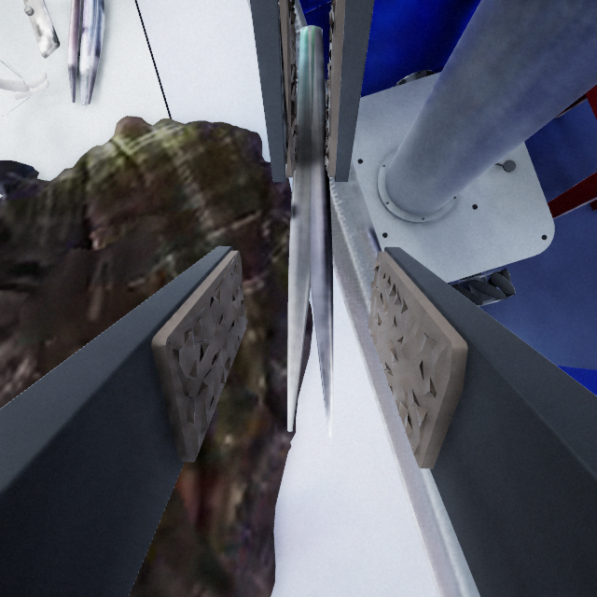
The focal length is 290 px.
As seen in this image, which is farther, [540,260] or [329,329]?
[540,260]

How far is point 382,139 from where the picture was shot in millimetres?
688

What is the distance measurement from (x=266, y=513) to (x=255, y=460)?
36mm

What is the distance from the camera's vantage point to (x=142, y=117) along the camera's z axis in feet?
0.697

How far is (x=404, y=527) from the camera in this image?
7.55 inches

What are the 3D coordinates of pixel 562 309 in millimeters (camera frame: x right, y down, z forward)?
(865, 35, 942)

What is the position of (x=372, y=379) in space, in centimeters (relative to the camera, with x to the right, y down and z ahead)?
(5.1, 5.5, 19.7)

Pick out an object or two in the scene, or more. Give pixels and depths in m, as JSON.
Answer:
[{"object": "long metal tweezers", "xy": [319, 273], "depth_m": 0.104}]

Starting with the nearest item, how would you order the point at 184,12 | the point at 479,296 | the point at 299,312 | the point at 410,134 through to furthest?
the point at 299,312, the point at 184,12, the point at 410,134, the point at 479,296

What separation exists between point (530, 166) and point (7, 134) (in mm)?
907

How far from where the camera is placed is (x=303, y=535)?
0.635ft

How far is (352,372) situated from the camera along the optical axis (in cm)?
19.8

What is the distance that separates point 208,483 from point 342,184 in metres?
0.220

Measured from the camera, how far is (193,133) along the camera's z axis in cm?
20.2

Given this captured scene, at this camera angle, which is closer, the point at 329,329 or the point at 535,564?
the point at 535,564

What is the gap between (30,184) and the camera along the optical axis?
208 millimetres

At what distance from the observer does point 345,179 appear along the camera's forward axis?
0.090 m

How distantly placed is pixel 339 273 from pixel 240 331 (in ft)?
0.435
